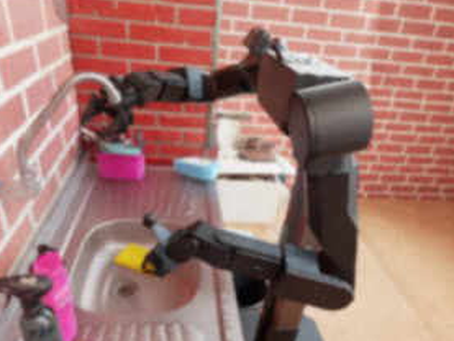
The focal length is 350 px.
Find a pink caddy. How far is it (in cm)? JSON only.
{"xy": [108, 171], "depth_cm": 131.0}
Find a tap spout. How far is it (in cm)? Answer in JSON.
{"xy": [38, 125], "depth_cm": 65.2}
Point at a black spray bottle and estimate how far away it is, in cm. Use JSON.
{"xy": [36, 333], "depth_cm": 55.0}
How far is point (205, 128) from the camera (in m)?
1.42
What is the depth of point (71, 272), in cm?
90.5
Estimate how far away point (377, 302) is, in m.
2.08
